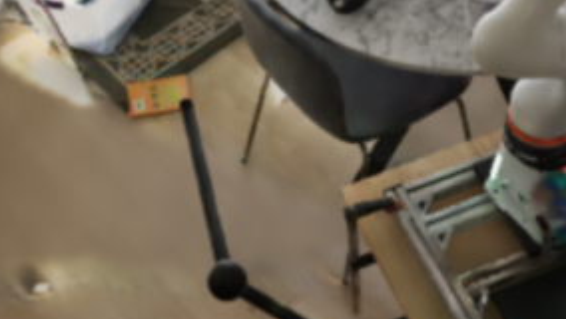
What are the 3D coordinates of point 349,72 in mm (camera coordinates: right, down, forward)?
(171, -222, 2321)

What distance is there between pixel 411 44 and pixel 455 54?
0.095 meters

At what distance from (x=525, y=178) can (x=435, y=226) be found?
0.594 feet

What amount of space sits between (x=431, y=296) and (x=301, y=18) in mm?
708

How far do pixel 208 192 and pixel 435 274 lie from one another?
0.449 metres

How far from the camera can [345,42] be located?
1940 millimetres

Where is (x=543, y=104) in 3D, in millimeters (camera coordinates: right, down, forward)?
(416, -88, 1459)

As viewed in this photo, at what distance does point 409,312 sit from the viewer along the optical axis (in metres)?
1.578

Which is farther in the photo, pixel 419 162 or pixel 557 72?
pixel 419 162

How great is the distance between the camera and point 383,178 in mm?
1754

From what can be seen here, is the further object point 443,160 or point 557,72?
point 443,160

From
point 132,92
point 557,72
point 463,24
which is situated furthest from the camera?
point 132,92

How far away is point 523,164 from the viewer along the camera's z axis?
1556mm

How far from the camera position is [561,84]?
143.2 centimetres

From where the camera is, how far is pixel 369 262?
5.808ft

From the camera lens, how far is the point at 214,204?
1351mm

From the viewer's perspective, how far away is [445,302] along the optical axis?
155.1 cm
